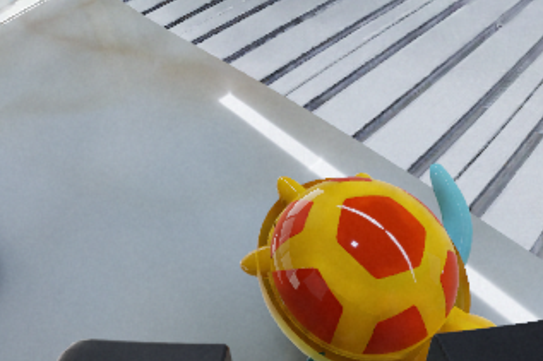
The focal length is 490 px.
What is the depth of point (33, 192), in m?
0.266
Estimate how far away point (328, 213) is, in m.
0.144
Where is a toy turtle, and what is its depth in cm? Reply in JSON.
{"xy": [343, 279], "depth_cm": 13.3}
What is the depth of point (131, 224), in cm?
24.6
